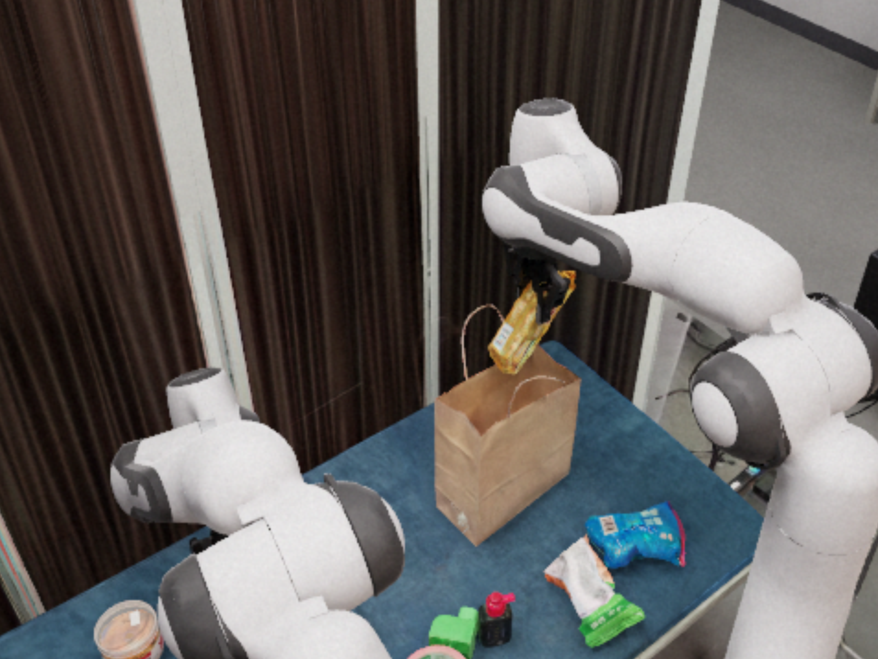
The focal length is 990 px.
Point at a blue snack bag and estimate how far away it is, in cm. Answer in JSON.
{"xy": [646, 531], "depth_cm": 160.2}
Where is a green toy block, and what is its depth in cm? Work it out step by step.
Location: (440, 628)
Edges: (430, 630), (474, 636)
Apparent size = sqrt((474 - 430)^2 + (636 - 630)^2) = 44 px
True size: about 6.4 cm
Depth = focal length * true size / apparent size = 990 * 6.4 / 44 = 144.0 cm
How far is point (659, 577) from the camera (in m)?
1.591
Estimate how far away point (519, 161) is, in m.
1.287
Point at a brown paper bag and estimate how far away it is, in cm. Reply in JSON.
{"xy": [485, 459], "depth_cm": 151.2}
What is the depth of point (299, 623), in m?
0.829
